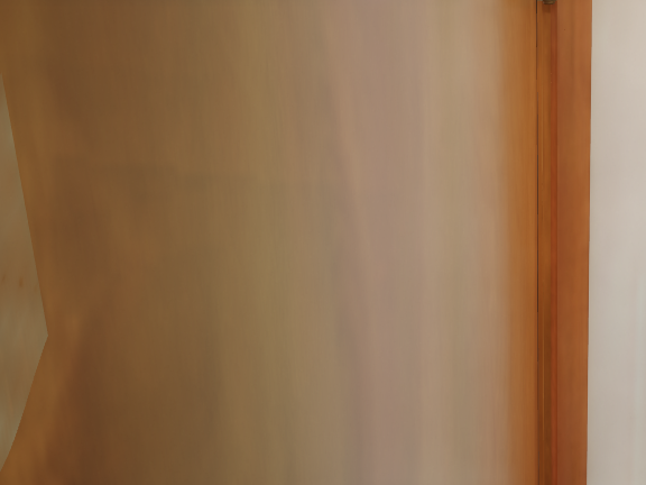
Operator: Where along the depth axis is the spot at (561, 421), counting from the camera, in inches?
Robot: 40.8 in.
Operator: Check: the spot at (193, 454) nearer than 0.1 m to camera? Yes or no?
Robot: No.
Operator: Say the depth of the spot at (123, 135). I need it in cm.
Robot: 20.4 cm.
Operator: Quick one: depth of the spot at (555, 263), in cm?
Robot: 98.3 cm.
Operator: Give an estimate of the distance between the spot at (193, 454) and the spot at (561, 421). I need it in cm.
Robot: 86.1 cm.
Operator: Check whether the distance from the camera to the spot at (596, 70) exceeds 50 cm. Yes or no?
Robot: Yes.
